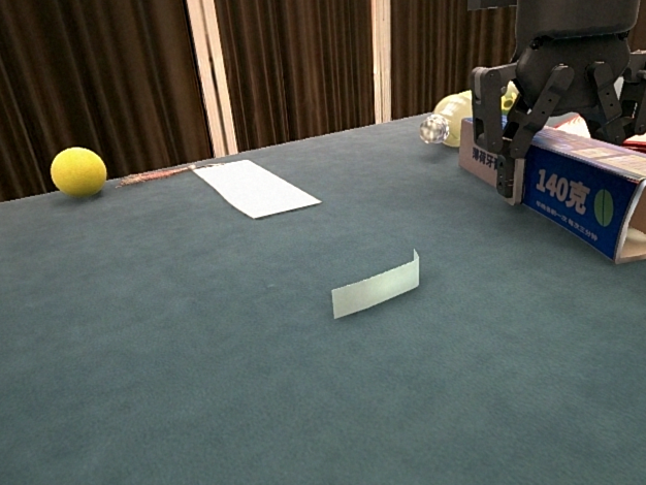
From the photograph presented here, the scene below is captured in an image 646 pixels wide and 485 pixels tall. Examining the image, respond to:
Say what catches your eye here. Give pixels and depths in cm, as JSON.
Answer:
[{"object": "white bookmark", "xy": [238, 190], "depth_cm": 47.2}, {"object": "yellow ball", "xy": [85, 176], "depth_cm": 47.8}]

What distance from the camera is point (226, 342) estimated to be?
0.780ft

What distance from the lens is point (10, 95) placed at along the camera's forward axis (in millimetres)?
885

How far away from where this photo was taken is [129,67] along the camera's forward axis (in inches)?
36.47

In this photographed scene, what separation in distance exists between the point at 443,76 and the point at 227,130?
700 millimetres

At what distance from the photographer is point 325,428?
0.180 m

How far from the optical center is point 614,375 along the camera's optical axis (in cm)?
19.3

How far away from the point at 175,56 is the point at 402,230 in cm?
79.0

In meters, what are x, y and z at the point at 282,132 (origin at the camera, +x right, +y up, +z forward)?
(-0.102, 0.275, 1.154)

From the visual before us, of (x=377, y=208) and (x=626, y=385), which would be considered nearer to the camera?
(x=626, y=385)

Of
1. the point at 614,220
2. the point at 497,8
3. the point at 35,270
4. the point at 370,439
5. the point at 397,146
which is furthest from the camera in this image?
the point at 497,8

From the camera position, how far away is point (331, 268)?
0.989ft

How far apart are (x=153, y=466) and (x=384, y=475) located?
0.085 metres

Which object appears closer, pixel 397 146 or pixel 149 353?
pixel 149 353

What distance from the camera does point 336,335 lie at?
0.234 m

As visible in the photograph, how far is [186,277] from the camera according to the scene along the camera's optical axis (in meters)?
0.309

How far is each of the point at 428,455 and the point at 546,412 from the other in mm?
51

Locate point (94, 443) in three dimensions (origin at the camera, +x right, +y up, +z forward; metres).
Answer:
(-0.091, -0.080, 0.183)
